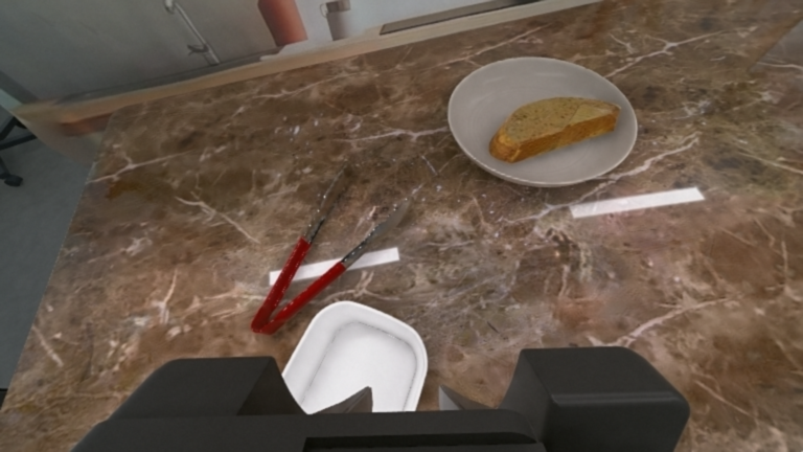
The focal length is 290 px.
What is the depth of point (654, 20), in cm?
54.1
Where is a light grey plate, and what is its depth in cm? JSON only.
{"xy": [481, 93], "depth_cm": 46.8}
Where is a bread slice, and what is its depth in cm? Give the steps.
Location: (525, 127)
Opposite edges: (545, 99), (560, 147)
Apparent size = sqrt((560 - 545)**2 + (147 - 99)**2) = 50 px
True size ~ 7.3 cm
Distance = focal length * true size / apparent size = 290 * 7.3 / 50 = 42.3 cm
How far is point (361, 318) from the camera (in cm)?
31.1
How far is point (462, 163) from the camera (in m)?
0.420
